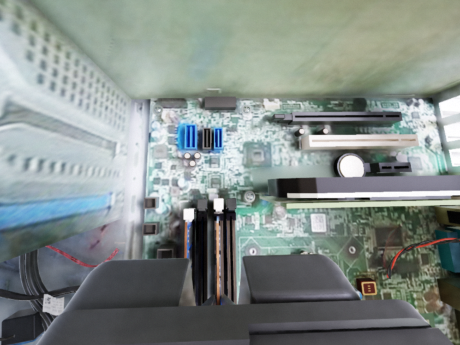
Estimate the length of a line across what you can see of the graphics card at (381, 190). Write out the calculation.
True size ≈ 1.5 cm
Edge pixels: (381, 176), (382, 206)
Apparent size = √((382 - 381)² + (206 - 176)²) = 30 px
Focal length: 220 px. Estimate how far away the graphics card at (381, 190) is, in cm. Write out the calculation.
Depth = focal length · true size / apparent size = 220 · 1.5 / 30 = 11.0 cm
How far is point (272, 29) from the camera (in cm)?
10.5
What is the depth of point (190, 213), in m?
0.144
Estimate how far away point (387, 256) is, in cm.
16.3
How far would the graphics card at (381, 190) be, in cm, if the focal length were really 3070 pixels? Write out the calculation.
Depth = focal length · true size / apparent size = 3070 · 1.5 / 30 = 153.5 cm
